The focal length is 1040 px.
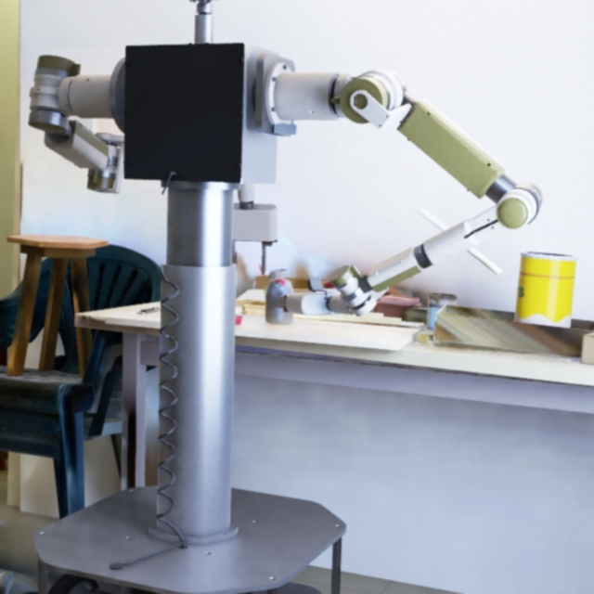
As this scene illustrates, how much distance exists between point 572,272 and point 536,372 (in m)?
0.28

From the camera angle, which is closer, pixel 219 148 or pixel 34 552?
pixel 219 148

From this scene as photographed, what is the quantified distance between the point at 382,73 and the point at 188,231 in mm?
497

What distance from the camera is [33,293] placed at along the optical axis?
295.6cm

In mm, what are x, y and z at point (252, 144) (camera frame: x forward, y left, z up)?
(2060, 87, 303)

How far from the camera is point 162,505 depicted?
2178 millimetres

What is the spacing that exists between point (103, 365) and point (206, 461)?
72.2 cm

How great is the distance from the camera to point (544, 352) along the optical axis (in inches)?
90.33

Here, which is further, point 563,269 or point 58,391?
point 58,391

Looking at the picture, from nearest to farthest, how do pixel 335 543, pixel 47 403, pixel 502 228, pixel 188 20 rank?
1. pixel 502 228
2. pixel 335 543
3. pixel 47 403
4. pixel 188 20

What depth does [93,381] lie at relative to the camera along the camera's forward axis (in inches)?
108.95

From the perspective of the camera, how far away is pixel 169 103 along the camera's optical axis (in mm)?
2070

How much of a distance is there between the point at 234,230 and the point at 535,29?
0.94 m

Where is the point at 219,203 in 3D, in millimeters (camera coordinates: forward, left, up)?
(2105, 157, 189)

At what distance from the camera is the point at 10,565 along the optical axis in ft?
9.82

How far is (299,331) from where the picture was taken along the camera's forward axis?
92.80 inches

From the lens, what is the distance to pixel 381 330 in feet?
8.03
